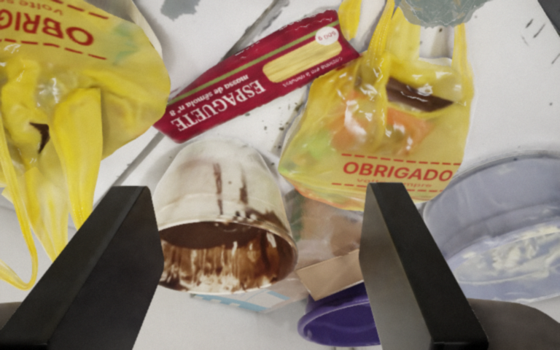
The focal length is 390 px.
The distance between the lens and the spot at pixel (454, 189) is 0.624 meters.
As the crow flies, the dark red pasta packet located at (273, 57) to the spot at pixel (415, 63) is 0.163 meters.
Seen from the camera, the spot at pixel (121, 36) lies at a depth of 0.342 meters.
The dark red pasta packet located at (273, 57) appears at a camera distance of 0.430 meters.
In terms of distance to the camera, between the yellow shopping bag located at (363, 111) and the spot at pixel (119, 20) the larger belongs to the yellow shopping bag located at (363, 111).
The camera is separated from the spot at pixel (415, 63) by 0.442 meters.
